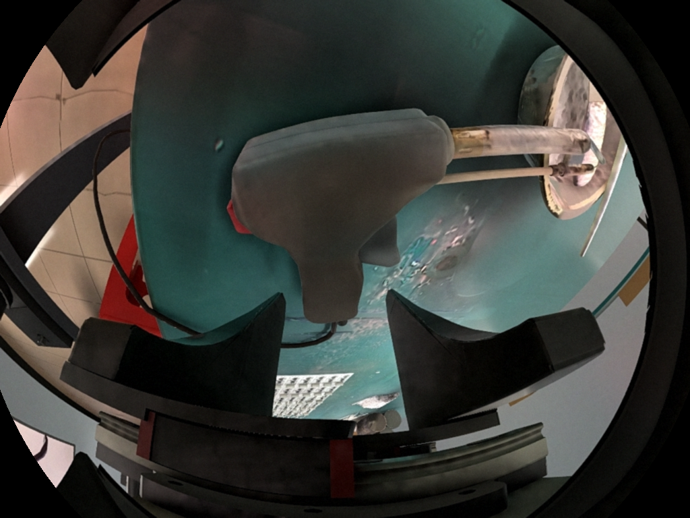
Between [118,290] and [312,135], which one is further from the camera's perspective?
[118,290]

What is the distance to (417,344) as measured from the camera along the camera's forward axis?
93mm

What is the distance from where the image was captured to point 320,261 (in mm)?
120

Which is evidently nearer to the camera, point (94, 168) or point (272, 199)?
point (272, 199)

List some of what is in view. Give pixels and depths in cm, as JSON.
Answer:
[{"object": "black power cord", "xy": [95, 177], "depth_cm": 14.7}, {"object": "grey soldering gun", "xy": [354, 208], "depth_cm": 9.6}, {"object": "long white stick", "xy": [605, 202], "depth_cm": 12.6}]

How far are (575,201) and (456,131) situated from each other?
0.14 metres

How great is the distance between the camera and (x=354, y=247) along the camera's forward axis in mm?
113

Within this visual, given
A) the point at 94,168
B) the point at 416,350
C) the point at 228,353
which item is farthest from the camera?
the point at 94,168

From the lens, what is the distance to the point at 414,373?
9.7cm

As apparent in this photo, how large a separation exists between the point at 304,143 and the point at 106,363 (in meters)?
0.08

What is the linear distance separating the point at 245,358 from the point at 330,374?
0.25 metres

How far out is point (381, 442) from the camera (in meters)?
0.06

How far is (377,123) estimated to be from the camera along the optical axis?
82 millimetres

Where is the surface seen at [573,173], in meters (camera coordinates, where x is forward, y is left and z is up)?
(0.089, -0.119, 0.045)

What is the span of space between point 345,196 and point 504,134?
0.229 feet

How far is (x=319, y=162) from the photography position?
0.08 m

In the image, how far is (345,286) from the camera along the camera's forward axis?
13.7 cm

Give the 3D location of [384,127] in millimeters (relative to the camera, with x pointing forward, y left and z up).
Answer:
(78, -13, 45)
